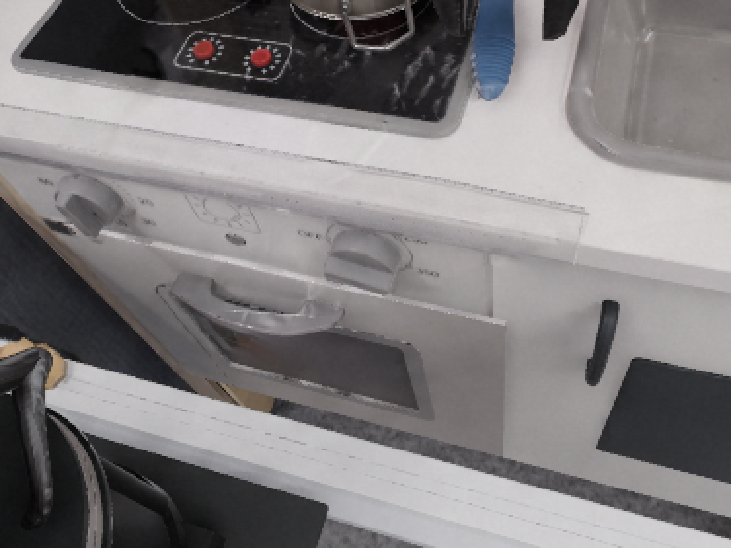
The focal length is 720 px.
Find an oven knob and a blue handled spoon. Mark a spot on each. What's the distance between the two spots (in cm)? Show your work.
Oven knob: at (375, 270), depth ≈ 39.9 cm
Blue handled spoon: at (488, 51), depth ≈ 38.0 cm
Gap in the image plane ≈ 13.2 cm
Depth gap = 39.9 − 38.0 = 1.9 cm
Total distance = √(gap in the image plane² + depth gap²) = √(13.2² + 1.9²) = 13.3 cm
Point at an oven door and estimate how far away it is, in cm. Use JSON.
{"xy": [332, 344], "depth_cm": 56.3}
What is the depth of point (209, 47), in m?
0.418
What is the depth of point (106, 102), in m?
0.412
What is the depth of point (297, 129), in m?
0.385
